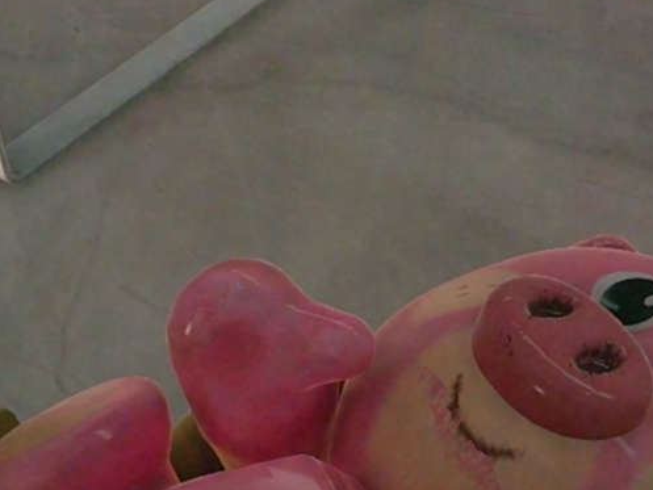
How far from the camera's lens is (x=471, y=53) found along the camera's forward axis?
343 millimetres

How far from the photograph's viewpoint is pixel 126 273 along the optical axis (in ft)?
0.94

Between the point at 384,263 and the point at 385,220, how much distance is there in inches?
0.56

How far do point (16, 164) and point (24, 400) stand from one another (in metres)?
0.07

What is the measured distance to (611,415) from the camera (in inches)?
2.86

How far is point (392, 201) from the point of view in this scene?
0.987ft

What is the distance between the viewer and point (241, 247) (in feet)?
0.95

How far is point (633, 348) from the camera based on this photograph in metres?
0.08

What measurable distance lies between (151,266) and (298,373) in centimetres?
20.8

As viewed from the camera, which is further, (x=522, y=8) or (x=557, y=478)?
(x=522, y=8)

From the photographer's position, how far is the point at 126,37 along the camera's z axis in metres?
0.35

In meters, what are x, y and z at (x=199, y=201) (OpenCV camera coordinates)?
(-0.030, -0.010, 0.303)

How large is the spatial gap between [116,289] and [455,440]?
0.21m

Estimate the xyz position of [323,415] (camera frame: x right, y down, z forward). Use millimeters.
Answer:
(0, 12, 89)

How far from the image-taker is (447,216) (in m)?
0.30

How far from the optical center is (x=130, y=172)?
311 millimetres

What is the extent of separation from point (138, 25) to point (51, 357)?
0.391 feet

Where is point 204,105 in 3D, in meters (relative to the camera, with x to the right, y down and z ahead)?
(-0.031, -0.035, 0.329)
